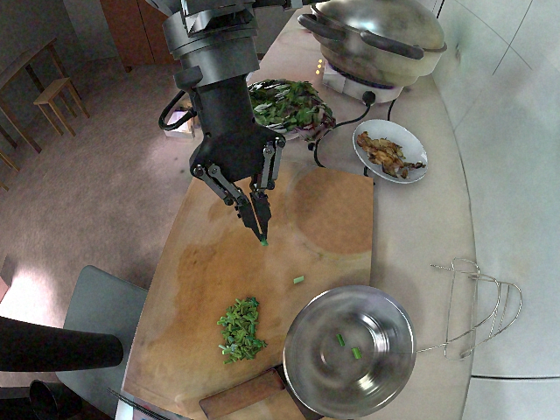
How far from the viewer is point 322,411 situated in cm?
20.9

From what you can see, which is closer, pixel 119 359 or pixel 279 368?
pixel 279 368

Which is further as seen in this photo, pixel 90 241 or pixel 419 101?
pixel 90 241

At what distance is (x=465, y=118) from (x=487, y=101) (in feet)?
0.34

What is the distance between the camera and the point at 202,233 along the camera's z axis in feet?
1.20

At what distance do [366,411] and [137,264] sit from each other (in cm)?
121.0

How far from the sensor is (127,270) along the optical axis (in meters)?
1.08

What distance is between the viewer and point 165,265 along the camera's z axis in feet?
1.11

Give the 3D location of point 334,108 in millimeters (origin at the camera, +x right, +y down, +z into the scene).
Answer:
(131, -243, 554)

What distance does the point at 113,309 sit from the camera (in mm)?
748

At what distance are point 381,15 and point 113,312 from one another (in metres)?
1.19

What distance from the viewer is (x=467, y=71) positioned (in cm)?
46.4

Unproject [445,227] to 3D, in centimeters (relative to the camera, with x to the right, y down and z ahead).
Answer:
(32.9, 3.4, 41.7)

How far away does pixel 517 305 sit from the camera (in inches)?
9.49

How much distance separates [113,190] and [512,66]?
1820 millimetres

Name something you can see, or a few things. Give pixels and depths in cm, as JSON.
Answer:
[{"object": "steamer", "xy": [387, 58], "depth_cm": 39.8}, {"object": "steel bowl", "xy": [308, 339], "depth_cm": 29.3}, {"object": "leafy greens", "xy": [297, 101], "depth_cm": 44.5}]

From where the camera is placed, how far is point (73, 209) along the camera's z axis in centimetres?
122.2

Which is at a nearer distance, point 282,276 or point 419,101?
point 282,276
